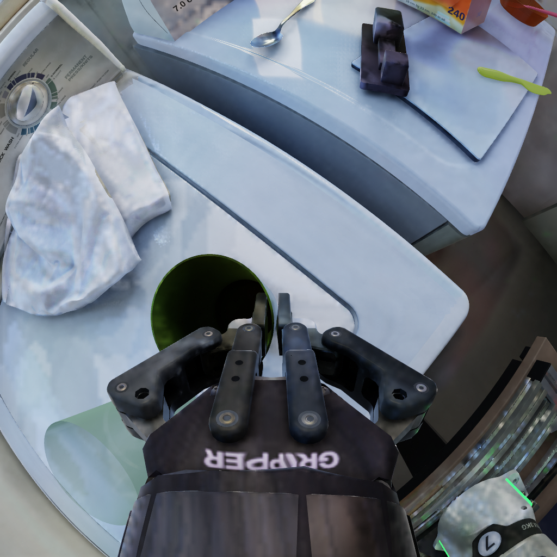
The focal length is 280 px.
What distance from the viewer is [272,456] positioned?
0.236ft

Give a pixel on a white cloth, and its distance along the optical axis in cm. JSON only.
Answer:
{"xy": [112, 179], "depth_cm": 25.7}

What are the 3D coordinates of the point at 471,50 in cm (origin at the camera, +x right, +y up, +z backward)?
(29.0, 34.2, -25.3)

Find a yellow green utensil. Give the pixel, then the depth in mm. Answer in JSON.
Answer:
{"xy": [527, 85], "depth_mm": 236}

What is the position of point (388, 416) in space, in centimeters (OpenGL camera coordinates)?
(3.9, -5.0, -8.8)

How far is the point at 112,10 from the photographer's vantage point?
36.0 cm

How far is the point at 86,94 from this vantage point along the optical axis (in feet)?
0.848

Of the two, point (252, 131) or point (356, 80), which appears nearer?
point (356, 80)

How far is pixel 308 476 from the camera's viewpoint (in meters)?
0.044

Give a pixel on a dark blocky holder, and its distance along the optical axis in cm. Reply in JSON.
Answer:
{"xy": [383, 60], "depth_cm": 23.1}

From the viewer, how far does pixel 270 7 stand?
0.304 m

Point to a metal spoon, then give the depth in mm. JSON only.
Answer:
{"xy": [271, 39], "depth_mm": 292}

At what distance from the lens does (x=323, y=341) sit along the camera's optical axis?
0.125 meters

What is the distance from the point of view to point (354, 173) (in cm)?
34.1

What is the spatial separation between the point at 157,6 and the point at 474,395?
1.659 metres

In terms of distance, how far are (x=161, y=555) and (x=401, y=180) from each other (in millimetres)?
334

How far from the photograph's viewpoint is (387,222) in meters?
0.398

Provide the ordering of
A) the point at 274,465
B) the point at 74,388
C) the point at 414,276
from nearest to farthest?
the point at 274,465, the point at 414,276, the point at 74,388

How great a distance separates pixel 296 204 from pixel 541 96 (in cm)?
107.6

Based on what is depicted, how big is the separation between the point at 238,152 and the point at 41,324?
0.343 m

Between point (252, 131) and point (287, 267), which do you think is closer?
point (287, 267)
